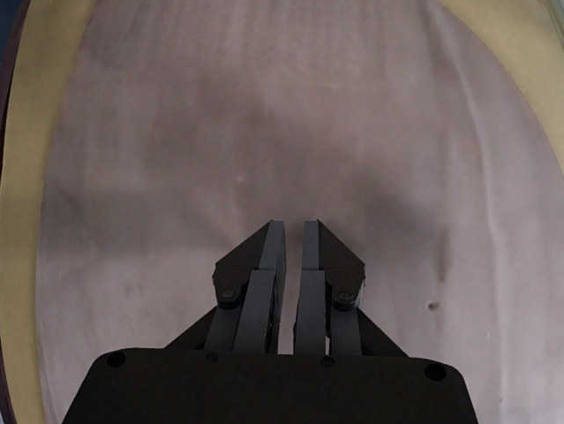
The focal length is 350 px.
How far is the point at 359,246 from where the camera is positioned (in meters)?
0.186

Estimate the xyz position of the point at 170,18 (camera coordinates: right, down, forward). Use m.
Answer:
(-0.082, -0.136, 0.215)

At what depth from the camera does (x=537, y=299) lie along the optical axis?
0.172 meters

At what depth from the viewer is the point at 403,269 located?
0.183 metres

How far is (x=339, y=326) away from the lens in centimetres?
10.0

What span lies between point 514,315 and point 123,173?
25.7cm

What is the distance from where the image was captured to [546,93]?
0.189m

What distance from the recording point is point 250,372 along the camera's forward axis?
65mm

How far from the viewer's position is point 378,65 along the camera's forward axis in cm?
19.7

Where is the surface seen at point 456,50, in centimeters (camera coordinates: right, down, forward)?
(11.4, -10.7, 19.4)

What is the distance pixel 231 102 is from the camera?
0.203 m

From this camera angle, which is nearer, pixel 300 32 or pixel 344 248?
pixel 344 248

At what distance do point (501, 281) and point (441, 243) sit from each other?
0.154 feet

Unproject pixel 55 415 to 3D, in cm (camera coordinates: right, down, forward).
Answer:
(-17.2, 15.0, 19.1)

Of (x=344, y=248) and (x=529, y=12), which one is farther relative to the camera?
(x=529, y=12)

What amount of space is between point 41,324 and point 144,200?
0.123m

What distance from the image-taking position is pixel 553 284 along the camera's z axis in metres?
0.171

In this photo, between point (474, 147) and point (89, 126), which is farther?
point (89, 126)

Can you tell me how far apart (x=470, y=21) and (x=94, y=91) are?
0.902ft

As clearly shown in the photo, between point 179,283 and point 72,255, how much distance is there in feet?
0.264

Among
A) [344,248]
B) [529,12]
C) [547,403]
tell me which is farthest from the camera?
[529,12]

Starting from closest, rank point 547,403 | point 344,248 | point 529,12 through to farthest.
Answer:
point 344,248
point 547,403
point 529,12

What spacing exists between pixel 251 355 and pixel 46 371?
0.224 meters
